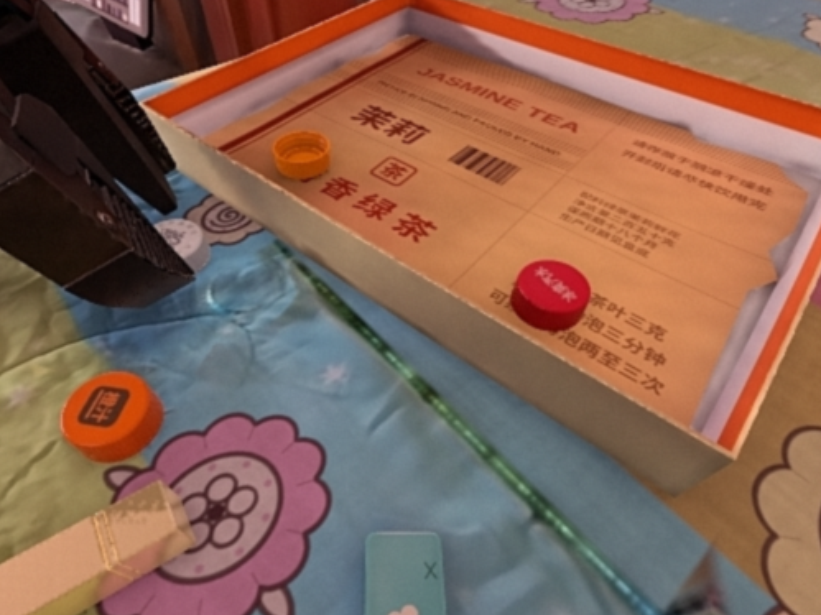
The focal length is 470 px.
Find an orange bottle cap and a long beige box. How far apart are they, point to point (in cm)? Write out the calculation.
Orange bottle cap: pixel (106, 402), depth ≈ 16.6 cm
Long beige box: pixel (143, 515), depth ≈ 13.8 cm
Difference across the image ≈ 4.0 cm
Depth difference = 16.6 − 13.8 = 2.8 cm
Total distance = √(difference across the image² + depth difference²) = √(4.0² + 2.8²) = 4.9 cm
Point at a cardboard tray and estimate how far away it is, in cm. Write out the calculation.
Position in the image: (497, 189)
Edge pixels: (229, 62), (799, 321)
Size in the image = √((799 − 229)² + (321 − 62)²) = 626 px
Real size ≈ 31.5 cm
Distance from the camera = focal length × real size / size in the image = 470 × 31.5 / 626 = 23.7 cm
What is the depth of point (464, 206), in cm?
24.5
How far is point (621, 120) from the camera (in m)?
0.296
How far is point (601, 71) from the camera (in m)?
0.302
